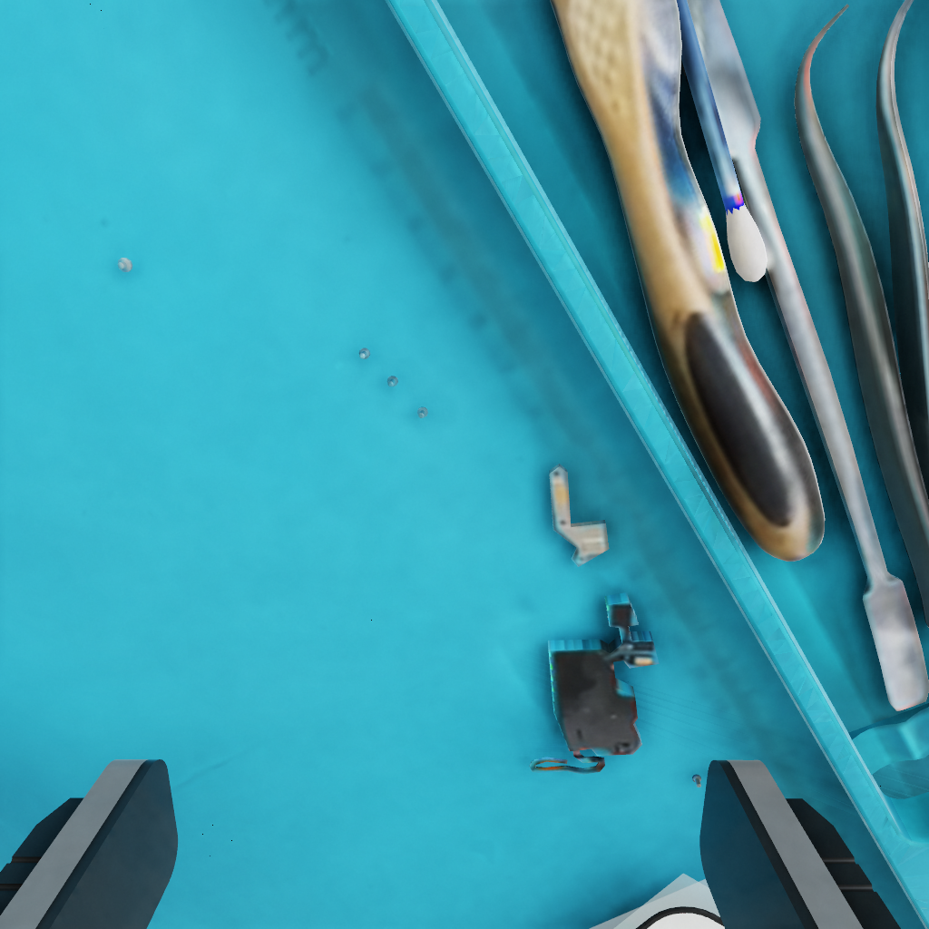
Operator: In gripper terms, how much left/right and up/down until the tool tip points at the curved tweezers seen at column 895, row 422? Roughly is fine.
Robot: Right: 3 inches and up: 2 inches
Operator: Is the toothbrush less than 3 inches from where the fingers end? Return a boolean.
Robot: False
Operator: To center the gripper on the small bracket, go left or right?
Robot: Right
